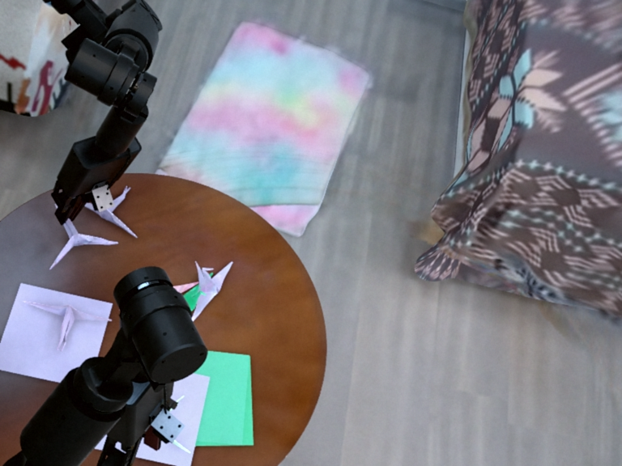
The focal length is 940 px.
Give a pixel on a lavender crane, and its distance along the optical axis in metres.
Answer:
(68,226), 1.478 metres

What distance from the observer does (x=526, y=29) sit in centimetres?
215.6

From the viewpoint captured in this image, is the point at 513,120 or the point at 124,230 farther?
the point at 513,120

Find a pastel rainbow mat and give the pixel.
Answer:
[292,142]

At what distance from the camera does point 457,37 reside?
2.78 meters

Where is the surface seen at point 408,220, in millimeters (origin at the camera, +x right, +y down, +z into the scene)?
(252, -32, 2414)

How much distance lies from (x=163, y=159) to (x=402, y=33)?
85.1cm

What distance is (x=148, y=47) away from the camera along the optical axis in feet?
4.24

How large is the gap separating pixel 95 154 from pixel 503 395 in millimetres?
1297

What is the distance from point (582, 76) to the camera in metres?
2.09

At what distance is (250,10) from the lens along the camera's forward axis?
2.65 meters

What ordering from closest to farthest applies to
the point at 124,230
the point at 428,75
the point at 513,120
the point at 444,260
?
the point at 124,230, the point at 513,120, the point at 444,260, the point at 428,75

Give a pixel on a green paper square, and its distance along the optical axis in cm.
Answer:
[227, 370], 146.9 cm

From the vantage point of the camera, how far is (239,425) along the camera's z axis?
142.9 centimetres

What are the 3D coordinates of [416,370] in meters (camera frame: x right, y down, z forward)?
(0.249, 0.324, 2.208)

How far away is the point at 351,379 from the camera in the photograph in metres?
2.16

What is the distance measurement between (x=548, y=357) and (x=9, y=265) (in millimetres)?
1368

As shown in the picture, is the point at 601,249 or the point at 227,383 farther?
the point at 601,249

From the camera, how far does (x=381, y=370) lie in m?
2.19

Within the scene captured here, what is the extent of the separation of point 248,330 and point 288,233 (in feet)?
2.67
